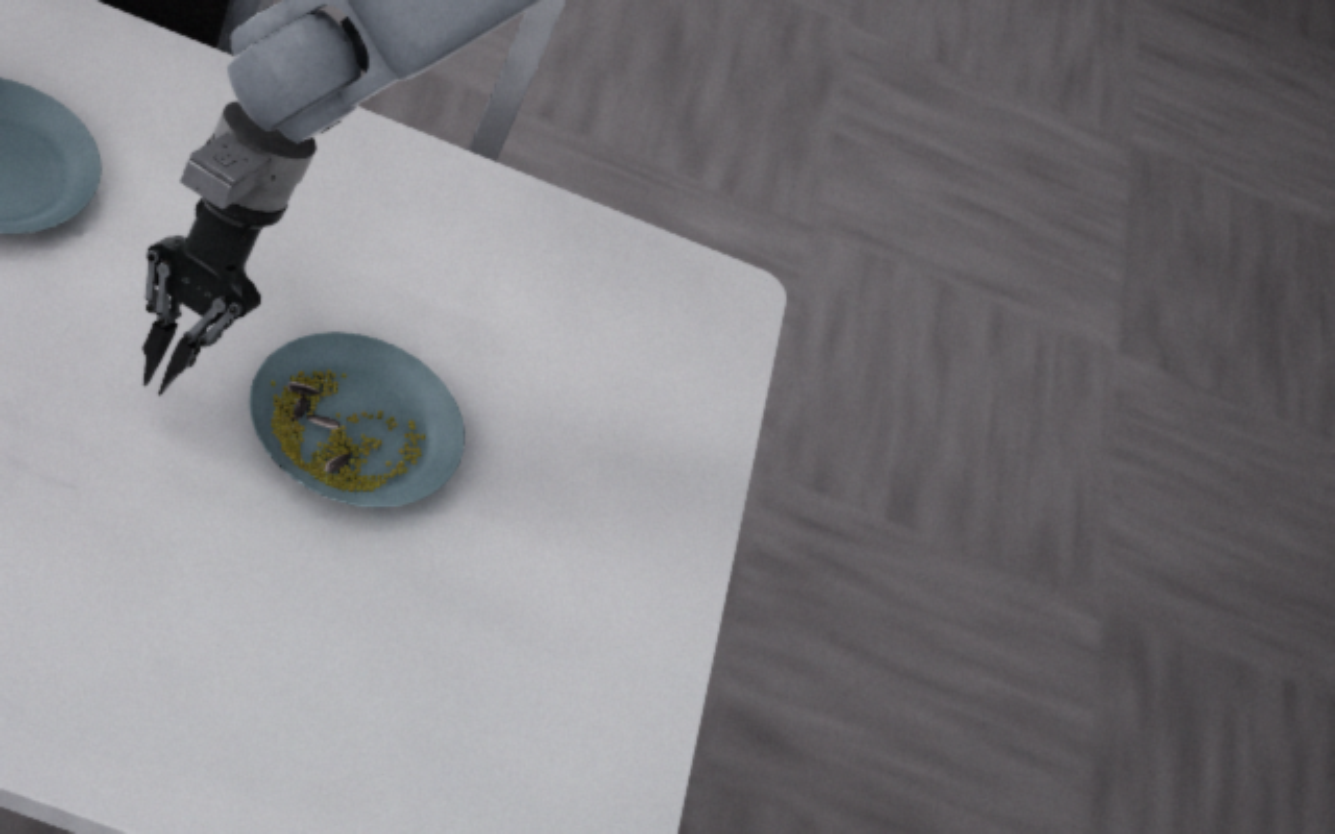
| width (the blue green plate at (401, 376)) | 18 cm |
